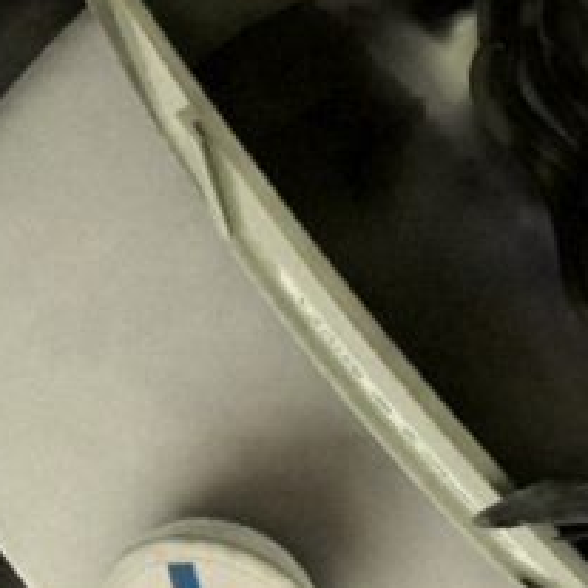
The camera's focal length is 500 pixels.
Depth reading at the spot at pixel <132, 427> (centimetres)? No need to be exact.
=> 14
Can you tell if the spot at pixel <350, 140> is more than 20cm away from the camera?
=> No
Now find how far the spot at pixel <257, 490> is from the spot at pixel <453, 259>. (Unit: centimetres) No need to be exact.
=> 9
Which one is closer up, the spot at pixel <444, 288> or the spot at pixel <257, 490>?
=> spot at pixel <444, 288>
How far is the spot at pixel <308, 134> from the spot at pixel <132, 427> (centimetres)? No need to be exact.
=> 10
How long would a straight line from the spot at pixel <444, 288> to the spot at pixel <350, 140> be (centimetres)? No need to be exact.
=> 4
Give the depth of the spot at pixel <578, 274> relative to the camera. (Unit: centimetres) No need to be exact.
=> 7
